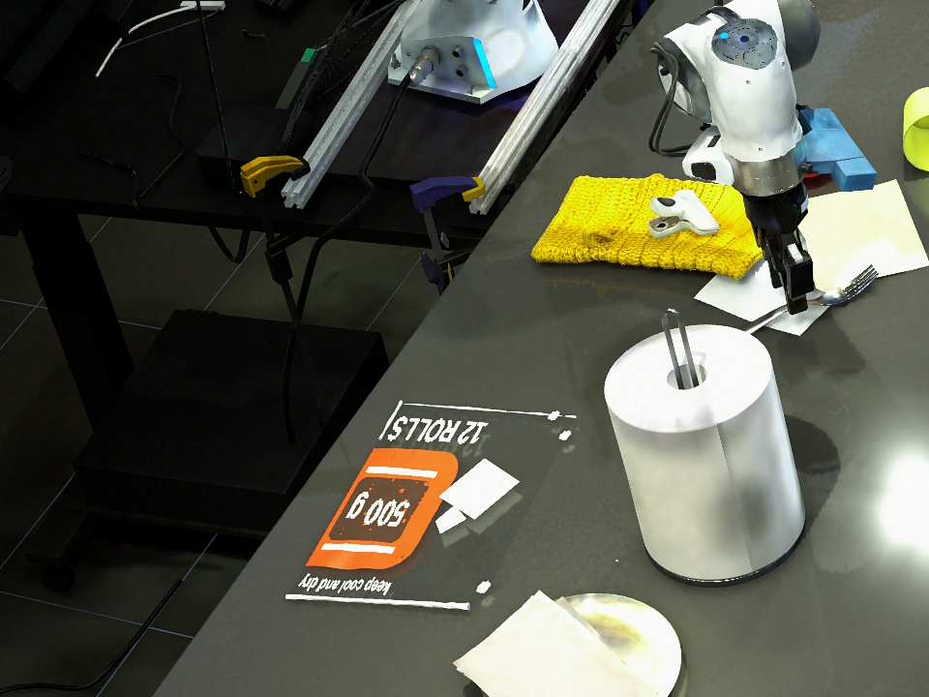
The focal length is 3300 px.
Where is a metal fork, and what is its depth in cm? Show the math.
Location: (850, 293)
Endpoints: (819, 304), (876, 272)
Size in pixels = sqrt((876 - 819)^2 + (304 - 272)^2) = 65 px
Physical size ≈ 7.2 cm
Depth = focal length * physical size / size in pixels = 3300 * 7.2 / 65 = 365.5 cm
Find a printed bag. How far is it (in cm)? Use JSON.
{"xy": [420, 522], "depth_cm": 352.4}
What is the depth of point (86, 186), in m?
4.28
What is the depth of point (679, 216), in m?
3.77
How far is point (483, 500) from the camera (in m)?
3.53
